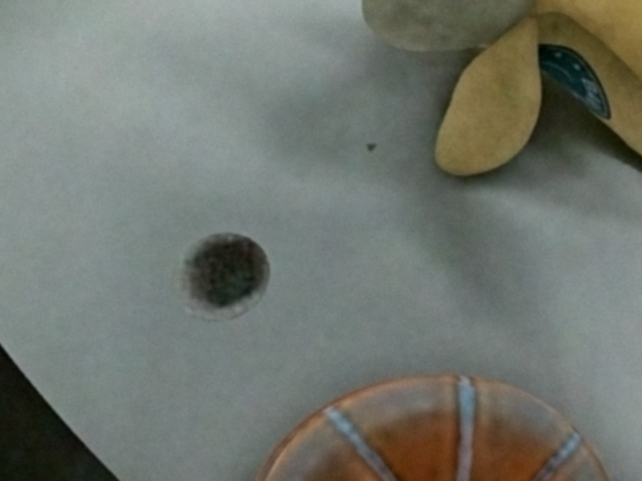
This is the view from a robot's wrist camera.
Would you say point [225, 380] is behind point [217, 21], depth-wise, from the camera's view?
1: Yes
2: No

2

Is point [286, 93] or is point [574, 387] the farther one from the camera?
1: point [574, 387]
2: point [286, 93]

2

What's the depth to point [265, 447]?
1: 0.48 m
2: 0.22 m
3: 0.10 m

3

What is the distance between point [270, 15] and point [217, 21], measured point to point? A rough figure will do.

0.02 m

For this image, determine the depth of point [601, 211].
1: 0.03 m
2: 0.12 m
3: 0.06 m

2

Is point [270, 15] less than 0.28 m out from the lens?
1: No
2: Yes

2

